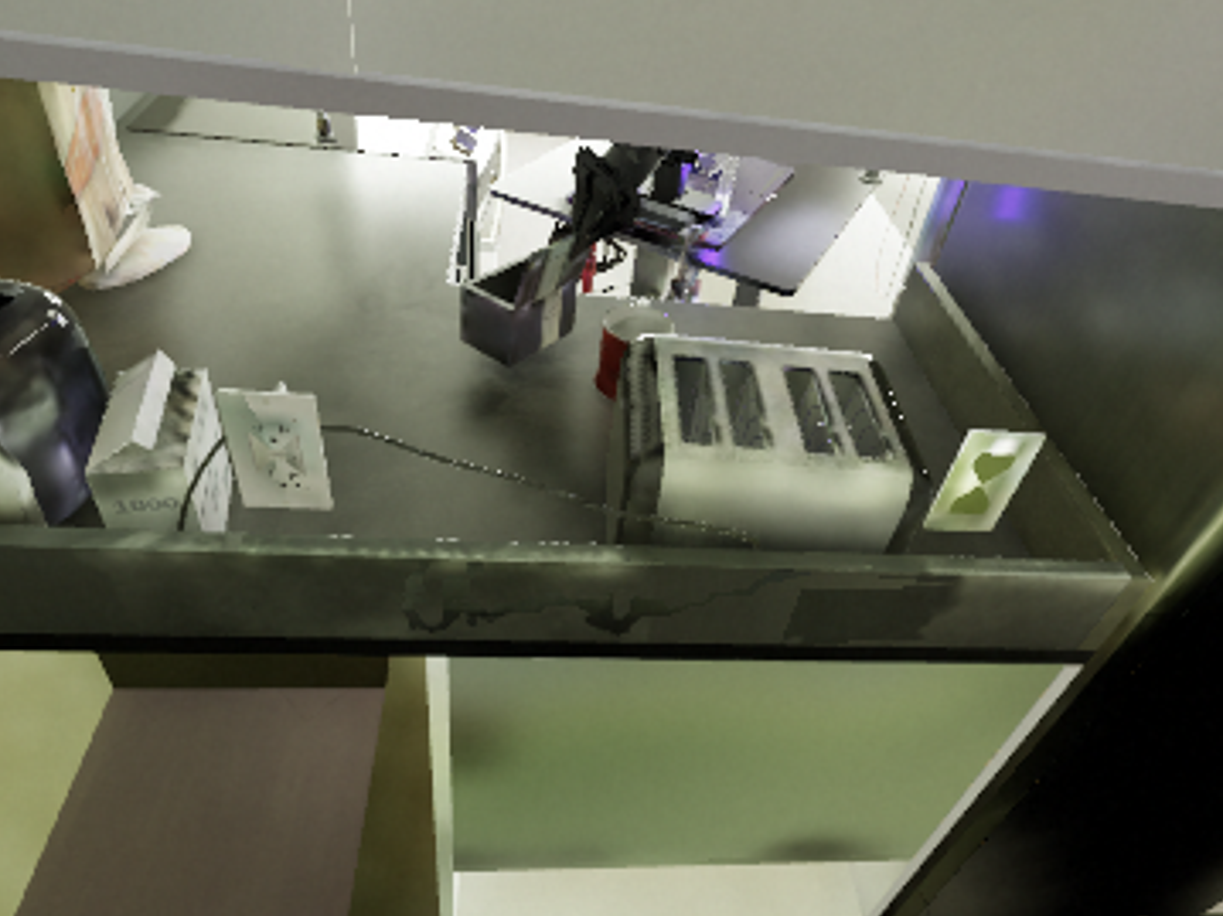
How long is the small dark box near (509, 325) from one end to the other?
16.8 centimetres
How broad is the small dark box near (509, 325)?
11.7 centimetres
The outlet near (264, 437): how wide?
6.5 centimetres
